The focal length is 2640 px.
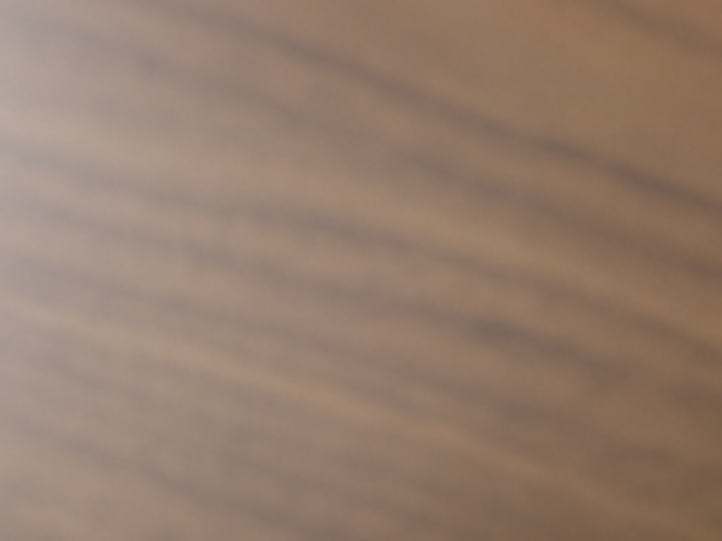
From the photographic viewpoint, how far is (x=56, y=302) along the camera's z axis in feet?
0.904

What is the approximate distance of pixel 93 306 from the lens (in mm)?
276

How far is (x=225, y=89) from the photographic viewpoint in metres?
0.274

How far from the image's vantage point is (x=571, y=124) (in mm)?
275

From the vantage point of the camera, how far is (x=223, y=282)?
0.276 meters

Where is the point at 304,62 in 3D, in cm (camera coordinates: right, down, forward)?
(-0.6, -2.2, 27.4)

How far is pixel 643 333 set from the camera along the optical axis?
276 mm

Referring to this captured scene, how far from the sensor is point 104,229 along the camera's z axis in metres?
0.275

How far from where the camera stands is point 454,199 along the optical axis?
275 millimetres

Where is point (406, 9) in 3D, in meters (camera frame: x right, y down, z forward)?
(0.005, -0.027, 0.274)

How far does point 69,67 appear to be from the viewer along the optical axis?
0.274m
